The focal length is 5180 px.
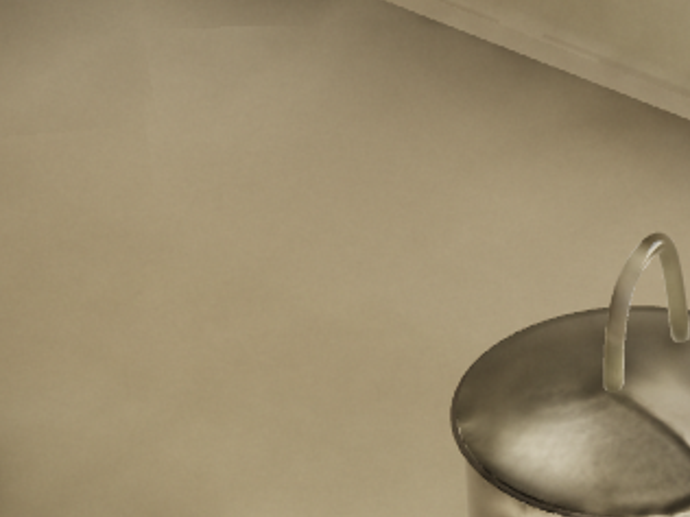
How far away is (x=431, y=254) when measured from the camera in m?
2.750

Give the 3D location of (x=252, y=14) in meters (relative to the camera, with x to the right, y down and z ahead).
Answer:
(-0.053, -0.140, 2.960)

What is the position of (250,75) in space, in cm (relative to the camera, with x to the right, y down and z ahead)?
(-5.3, -10.3, 290.6)

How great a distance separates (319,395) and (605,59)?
34.7 cm

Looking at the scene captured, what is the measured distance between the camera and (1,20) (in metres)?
2.964

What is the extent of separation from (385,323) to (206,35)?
31.0cm

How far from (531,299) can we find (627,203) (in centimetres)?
10.4

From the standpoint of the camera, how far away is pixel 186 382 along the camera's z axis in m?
2.659

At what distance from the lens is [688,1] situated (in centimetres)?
283.8

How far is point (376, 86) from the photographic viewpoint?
2891 millimetres

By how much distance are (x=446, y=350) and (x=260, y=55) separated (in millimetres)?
312

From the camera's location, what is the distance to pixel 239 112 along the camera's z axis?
9.428 feet

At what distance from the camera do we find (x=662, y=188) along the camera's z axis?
9.169 feet

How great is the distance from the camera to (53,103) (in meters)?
2.888

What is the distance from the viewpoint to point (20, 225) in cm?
278.6

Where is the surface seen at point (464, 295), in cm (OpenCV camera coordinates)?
(6.2, 1.9, 271.6)
